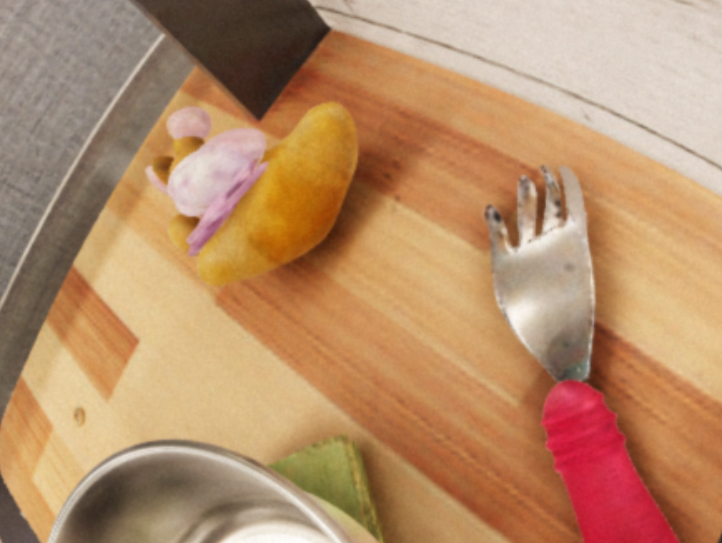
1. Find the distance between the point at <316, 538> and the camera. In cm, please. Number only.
14.1
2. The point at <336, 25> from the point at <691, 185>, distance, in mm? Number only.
135
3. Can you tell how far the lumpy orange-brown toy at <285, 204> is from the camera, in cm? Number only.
15.7
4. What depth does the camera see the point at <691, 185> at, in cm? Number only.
13.5
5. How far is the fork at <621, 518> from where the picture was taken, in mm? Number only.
110
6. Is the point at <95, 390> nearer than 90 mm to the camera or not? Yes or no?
No.
